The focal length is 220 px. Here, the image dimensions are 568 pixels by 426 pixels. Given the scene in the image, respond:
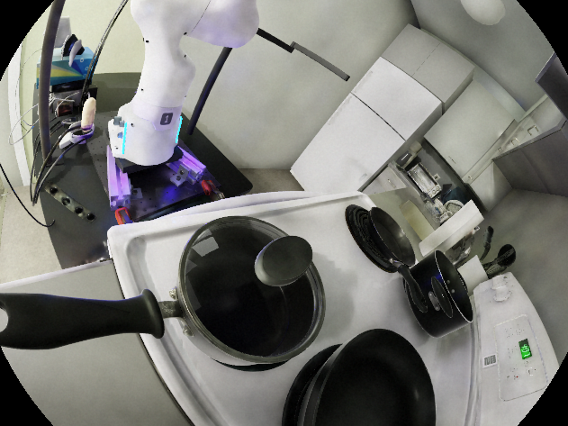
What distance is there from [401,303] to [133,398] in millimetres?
542

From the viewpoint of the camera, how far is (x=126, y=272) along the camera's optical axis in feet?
0.58

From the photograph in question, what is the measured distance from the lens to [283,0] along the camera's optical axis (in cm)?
85.4

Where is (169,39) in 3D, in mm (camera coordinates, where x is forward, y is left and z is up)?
(238, 187, 284)

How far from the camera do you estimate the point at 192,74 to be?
33.0 centimetres

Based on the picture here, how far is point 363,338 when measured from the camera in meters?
0.25

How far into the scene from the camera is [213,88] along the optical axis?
3.933 ft

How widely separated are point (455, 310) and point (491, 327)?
0.13 metres

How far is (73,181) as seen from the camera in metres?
0.33

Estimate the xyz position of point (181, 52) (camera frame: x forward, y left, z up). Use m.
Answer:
(0.289, 0.188, 0.292)

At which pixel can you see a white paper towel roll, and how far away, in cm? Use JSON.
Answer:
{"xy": [450, 234], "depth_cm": 62.5}

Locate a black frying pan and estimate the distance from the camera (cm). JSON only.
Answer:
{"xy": [386, 234], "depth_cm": 59.5}

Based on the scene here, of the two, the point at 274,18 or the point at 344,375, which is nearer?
the point at 344,375

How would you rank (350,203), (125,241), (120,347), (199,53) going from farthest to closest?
(199,53) → (350,203) → (125,241) → (120,347)

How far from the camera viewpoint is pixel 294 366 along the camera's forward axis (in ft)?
0.73

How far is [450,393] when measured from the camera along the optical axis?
0.23 meters

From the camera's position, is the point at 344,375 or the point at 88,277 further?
the point at 344,375

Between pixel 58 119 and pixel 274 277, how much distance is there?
0.81m

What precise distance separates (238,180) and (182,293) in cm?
57.5
